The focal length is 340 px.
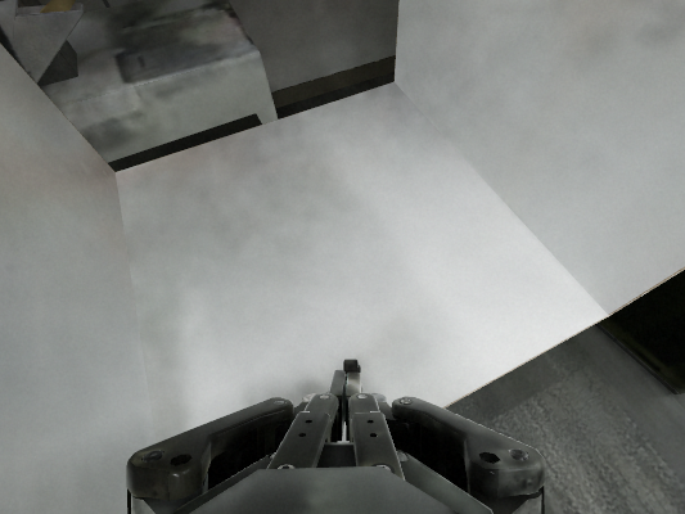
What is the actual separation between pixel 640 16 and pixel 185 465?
243mm

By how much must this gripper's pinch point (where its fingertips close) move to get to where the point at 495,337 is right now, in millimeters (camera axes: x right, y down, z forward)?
(97, -21, 26)

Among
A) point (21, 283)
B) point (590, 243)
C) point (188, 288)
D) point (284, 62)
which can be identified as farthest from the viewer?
point (284, 62)

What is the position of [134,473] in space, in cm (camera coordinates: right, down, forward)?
(-5.9, 6.2, 10.2)

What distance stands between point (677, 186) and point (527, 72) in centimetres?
10.5

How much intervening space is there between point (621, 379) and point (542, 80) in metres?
0.769

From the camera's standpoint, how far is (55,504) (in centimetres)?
12.8

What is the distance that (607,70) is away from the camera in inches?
6.41

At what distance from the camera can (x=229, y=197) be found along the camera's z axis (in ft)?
0.974

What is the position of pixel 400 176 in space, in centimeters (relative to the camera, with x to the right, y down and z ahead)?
(5.1, -6.9, 29.6)

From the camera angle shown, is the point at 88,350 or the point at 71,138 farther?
the point at 71,138

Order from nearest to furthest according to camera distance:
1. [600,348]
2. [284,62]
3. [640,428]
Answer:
[640,428] → [600,348] → [284,62]

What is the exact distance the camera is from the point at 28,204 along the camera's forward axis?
0.608 ft

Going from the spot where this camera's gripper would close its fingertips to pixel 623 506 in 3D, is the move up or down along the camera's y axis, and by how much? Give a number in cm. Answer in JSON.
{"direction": "down", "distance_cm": 37.0}

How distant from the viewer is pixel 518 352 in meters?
0.212

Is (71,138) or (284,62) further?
(284,62)

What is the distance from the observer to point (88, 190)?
0.255 metres

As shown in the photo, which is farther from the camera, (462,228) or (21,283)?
(462,228)

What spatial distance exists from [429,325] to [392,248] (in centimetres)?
6.5

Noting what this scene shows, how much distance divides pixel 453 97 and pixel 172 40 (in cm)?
70.4

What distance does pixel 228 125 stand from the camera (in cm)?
37.2

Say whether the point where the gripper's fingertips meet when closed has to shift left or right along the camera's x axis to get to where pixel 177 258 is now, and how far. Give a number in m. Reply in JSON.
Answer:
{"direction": "left", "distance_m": 0.127}

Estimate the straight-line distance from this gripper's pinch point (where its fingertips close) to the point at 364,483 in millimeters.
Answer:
140

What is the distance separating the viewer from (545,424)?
26.04 inches

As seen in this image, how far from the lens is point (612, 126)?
6.72 inches

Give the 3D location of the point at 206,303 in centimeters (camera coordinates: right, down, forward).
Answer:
(-9.5, 3.3, 24.7)

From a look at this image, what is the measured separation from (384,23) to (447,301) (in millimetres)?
1235
